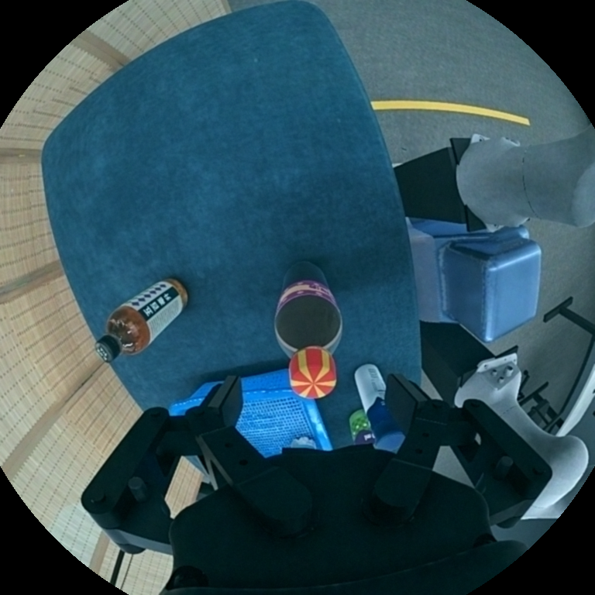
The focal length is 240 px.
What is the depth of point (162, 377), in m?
0.449
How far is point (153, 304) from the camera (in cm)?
27.7
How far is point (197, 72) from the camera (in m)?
0.239
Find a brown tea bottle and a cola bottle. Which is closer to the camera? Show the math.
Brown tea bottle: at (167, 304), depth ≈ 30.7 cm
Cola bottle: at (318, 312), depth ≈ 18.8 cm
Compare the depths: 18.8 < 30.7
Closer to the camera: cola bottle
